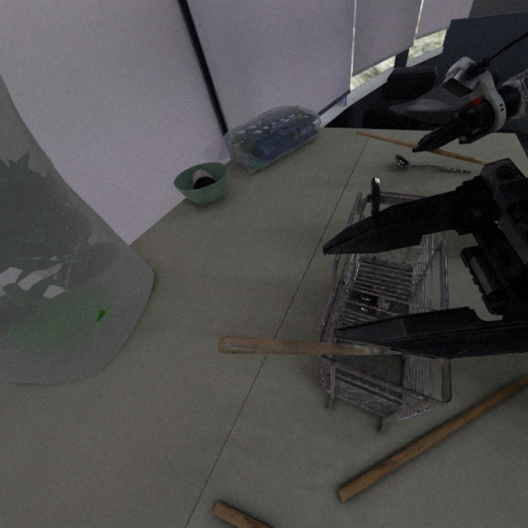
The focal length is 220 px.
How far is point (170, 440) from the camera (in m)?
0.247
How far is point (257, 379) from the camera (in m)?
0.278
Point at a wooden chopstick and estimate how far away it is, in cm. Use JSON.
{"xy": [261, 346], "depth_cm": 11.1}
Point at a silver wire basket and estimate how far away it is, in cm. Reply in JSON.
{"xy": [390, 276], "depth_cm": 33.3}
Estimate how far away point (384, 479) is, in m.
0.208
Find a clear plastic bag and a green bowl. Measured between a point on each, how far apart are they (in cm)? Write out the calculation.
Clear plastic bag: at (265, 139), depth ≈ 59.0 cm
Green bowl: at (221, 185), depth ≈ 52.9 cm
Gap across the image ≈ 17.1 cm
Depth gap = 59.0 - 52.9 = 6.1 cm
Straight-line distance = √(gap across the image² + depth gap²) = √(17.1² + 6.1²) = 18.2 cm
